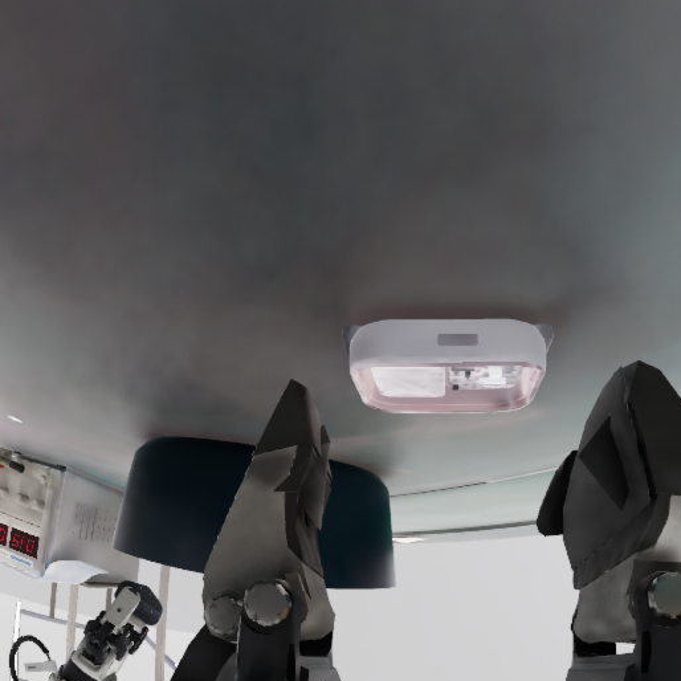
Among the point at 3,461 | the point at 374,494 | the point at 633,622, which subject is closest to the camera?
the point at 633,622

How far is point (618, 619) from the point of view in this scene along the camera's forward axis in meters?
0.07

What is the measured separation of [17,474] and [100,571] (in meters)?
0.17

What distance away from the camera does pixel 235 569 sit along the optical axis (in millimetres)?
88

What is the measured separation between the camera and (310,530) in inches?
4.07

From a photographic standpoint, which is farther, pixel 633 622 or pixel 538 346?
pixel 538 346

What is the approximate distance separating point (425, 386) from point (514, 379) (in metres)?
0.02

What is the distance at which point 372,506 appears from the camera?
27.9 centimetres

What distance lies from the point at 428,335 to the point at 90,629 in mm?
560

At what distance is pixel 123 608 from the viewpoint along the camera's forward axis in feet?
1.52

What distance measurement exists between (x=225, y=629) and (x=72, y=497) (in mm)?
682

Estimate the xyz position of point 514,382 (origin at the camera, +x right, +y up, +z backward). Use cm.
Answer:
(4.5, -1.2, -12.8)

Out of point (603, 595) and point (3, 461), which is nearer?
point (603, 595)

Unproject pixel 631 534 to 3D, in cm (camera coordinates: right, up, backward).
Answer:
(4.7, -3.6, -7.3)

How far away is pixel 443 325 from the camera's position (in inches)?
4.27

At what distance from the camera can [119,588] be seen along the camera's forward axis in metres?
0.52

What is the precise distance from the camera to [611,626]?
72mm
